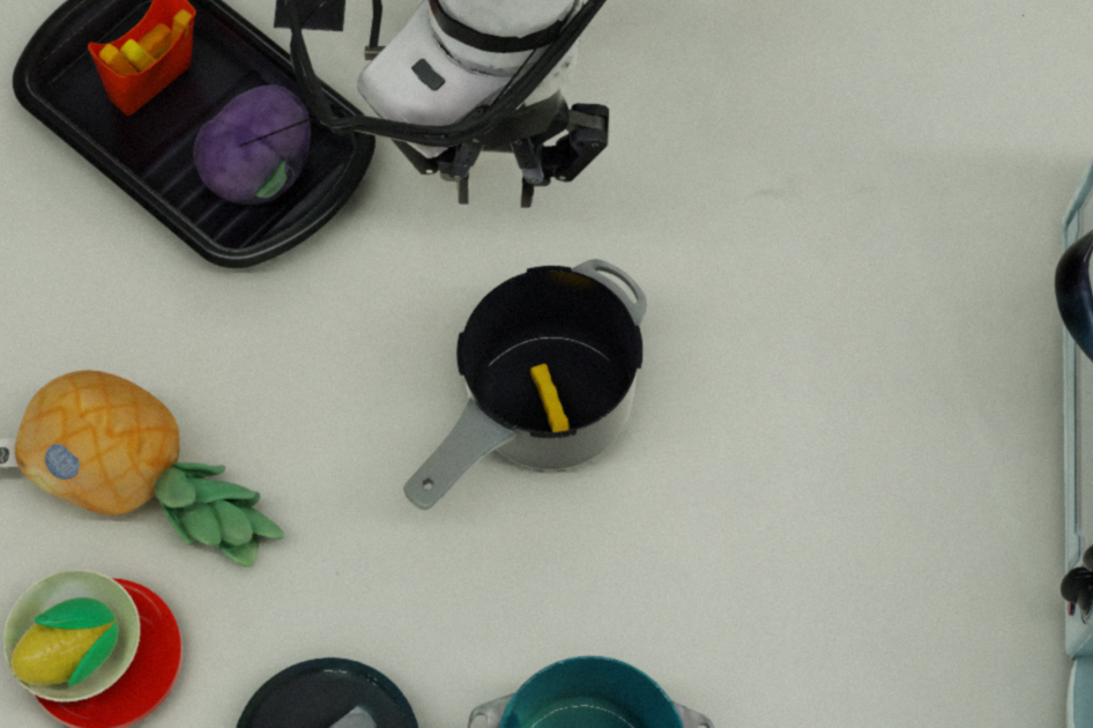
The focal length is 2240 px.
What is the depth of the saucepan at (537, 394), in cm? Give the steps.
True span ≈ 11.7 cm
Edges: (457, 365), (623, 425)
Span in pixels = sqrt((623 - 457)^2 + (425 - 365)^2) = 177 px
Distance = focal length * true span / span in pixels = 2240 * 11.7 / 177 = 148.1 cm
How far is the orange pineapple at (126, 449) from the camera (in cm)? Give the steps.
True span ≈ 8.1 cm
Edges: (106, 515), (146, 390)
Span in pixels = sqrt((146 - 106)^2 + (515 - 390)^2) = 131 px
Distance = focal length * true span / span in pixels = 2240 * 8.1 / 131 = 138.5 cm
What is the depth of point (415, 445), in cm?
147.6
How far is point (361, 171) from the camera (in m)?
1.540
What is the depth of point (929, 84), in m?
1.636
